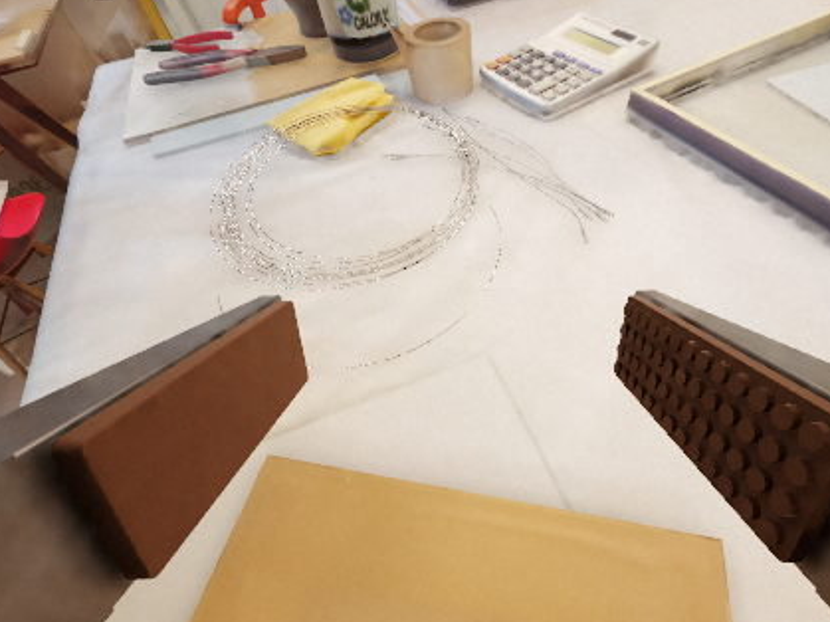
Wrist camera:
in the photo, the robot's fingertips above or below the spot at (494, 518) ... above
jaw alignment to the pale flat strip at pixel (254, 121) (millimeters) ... 202 left and 95 up
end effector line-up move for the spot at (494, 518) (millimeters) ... 16 right and 101 down
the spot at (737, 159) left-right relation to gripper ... right
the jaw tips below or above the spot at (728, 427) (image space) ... above
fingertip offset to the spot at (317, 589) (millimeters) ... 61 left, 122 down and 10 forward
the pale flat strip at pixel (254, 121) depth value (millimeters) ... 379
